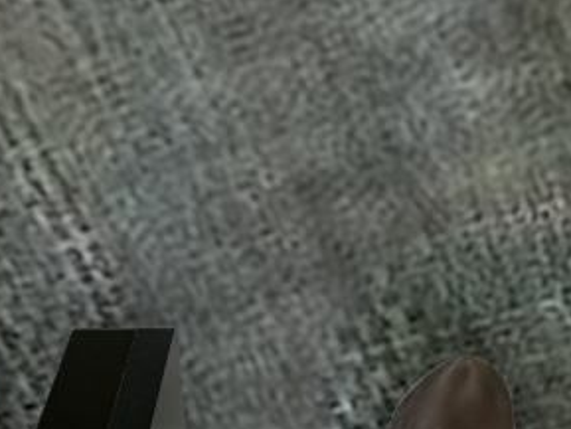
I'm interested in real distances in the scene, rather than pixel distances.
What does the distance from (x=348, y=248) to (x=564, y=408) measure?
23 millimetres

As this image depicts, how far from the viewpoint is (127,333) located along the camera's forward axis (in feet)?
0.40

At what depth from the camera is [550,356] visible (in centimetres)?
14.0

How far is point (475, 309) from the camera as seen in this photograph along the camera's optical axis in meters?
0.14

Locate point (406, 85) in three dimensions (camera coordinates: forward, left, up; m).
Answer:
(0.131, -0.009, 0.010)

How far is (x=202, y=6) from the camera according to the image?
0.13 metres

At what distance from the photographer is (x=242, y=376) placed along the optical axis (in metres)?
0.14

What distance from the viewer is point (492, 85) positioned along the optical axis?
0.428 ft

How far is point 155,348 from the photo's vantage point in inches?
4.70

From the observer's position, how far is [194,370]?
0.14m

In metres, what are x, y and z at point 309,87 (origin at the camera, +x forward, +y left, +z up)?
(0.131, -0.002, 0.009)

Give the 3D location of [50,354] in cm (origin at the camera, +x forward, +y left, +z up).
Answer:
(14.2, 1.9, -1.1)

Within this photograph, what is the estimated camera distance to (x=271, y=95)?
0.13 meters
